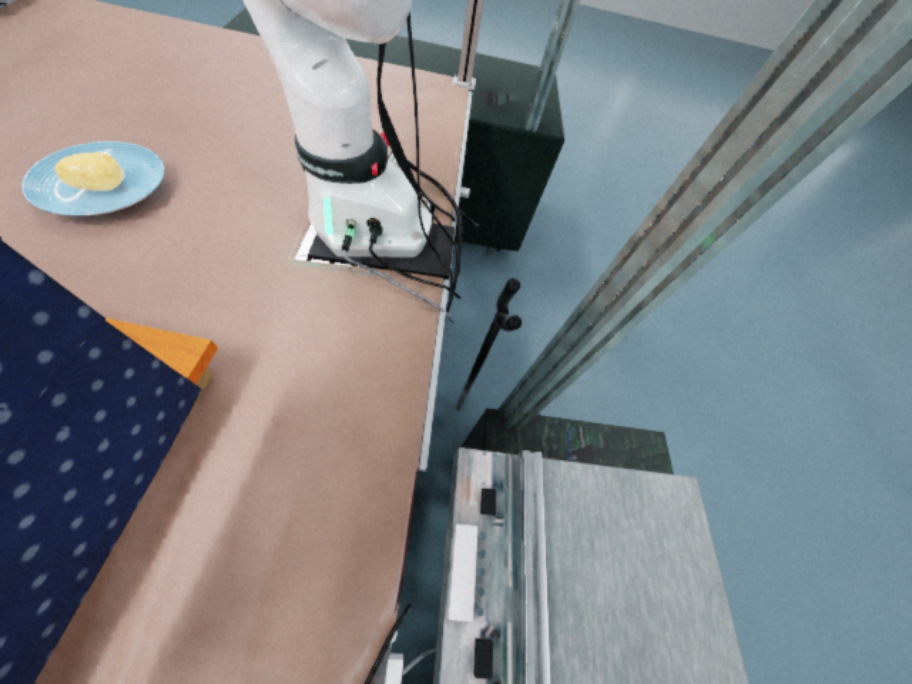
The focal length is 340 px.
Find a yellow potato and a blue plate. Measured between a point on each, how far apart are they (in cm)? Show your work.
Yellow potato: pixel (103, 167), depth ≈ 57.6 cm
Blue plate: pixel (46, 193), depth ≈ 57.6 cm
Offset across the image ≈ 10.6 cm
Depth offset = 57.6 - 57.6 = 0.0 cm
Total distance = √(offset across the image² + depth offset²) = √(10.6² + 0.0²) = 10.6 cm
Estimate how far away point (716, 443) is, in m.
1.388
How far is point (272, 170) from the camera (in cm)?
70.6
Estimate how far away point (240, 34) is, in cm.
96.1
